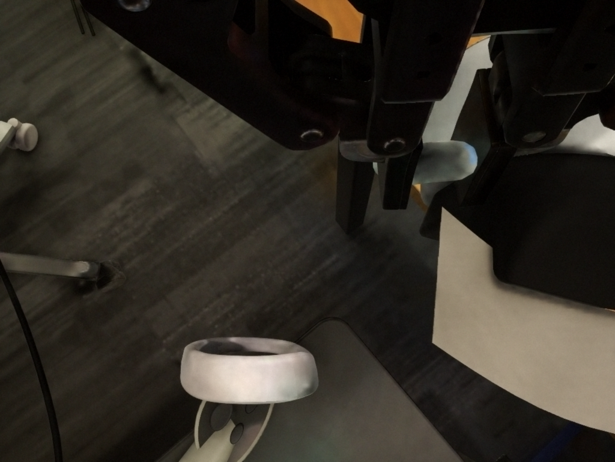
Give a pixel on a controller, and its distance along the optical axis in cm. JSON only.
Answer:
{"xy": [242, 391], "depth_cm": 35.5}

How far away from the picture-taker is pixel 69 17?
1361 millimetres

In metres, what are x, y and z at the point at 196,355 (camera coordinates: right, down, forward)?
(-0.071, 0.080, 0.372)

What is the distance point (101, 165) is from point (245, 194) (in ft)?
1.074

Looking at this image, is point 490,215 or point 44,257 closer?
point 490,215

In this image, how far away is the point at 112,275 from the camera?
45.48 inches

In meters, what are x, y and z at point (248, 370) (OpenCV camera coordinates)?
(-0.036, 0.086, 0.357)

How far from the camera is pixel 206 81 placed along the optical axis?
4.04 inches

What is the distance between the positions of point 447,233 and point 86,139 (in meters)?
1.260

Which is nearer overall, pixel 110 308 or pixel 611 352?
pixel 611 352

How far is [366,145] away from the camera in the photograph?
0.137 m

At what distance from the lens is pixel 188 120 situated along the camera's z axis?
1288 millimetres

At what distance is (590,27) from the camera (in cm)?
8.7

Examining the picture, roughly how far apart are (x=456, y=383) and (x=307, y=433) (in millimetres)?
776

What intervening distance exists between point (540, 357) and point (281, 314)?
1044mm

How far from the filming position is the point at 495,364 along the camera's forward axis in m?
0.147

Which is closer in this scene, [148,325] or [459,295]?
[459,295]

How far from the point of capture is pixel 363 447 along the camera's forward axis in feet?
1.405
